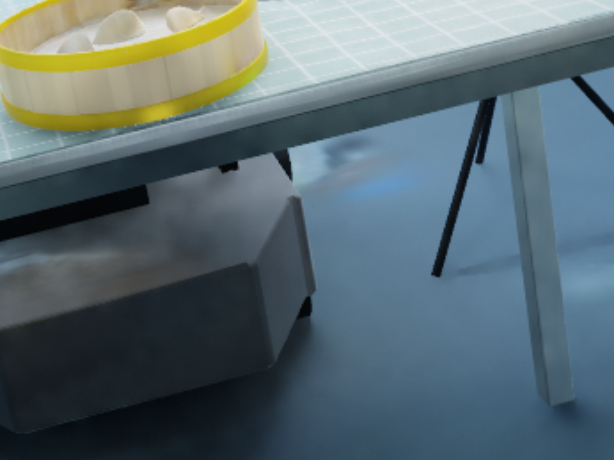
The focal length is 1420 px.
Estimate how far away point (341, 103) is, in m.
1.278
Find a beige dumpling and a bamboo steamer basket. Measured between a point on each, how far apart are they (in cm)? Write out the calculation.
Beige dumpling: pixel (114, 31), depth: about 140.7 cm
Bamboo steamer basket: pixel (178, 71), depth: about 124.6 cm
Gap across the image: about 6.8 cm
Depth gap = 140.7 - 124.6 = 16.1 cm
Distance = sqrt(gap across the image^2 + depth gap^2) = sqrt(6.8^2 + 16.1^2) = 17.5 cm
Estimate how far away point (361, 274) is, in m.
2.520
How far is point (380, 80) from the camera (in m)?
1.278
